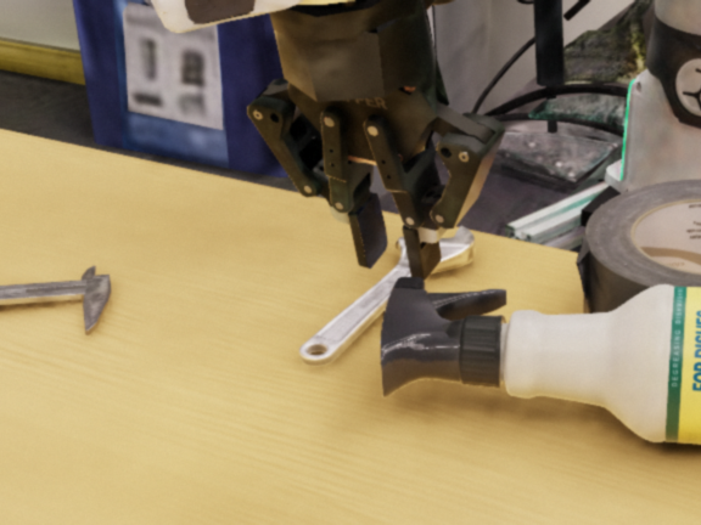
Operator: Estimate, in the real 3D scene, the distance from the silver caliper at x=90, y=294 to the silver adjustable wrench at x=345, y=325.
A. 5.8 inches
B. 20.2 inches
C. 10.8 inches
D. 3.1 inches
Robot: A. 5.8 inches
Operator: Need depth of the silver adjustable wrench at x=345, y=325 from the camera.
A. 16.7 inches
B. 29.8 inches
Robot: B. 29.8 inches
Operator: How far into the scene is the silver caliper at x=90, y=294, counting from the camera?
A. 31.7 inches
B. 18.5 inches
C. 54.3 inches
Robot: A. 31.7 inches
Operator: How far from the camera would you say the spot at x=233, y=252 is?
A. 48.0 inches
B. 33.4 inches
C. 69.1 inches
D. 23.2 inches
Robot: B. 33.4 inches
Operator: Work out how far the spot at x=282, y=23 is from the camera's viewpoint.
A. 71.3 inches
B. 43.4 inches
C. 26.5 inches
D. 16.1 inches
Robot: C. 26.5 inches
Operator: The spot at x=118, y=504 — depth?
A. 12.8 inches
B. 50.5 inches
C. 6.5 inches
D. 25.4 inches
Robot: D. 25.4 inches
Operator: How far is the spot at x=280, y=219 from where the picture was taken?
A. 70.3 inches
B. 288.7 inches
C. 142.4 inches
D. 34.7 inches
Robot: D. 34.7 inches
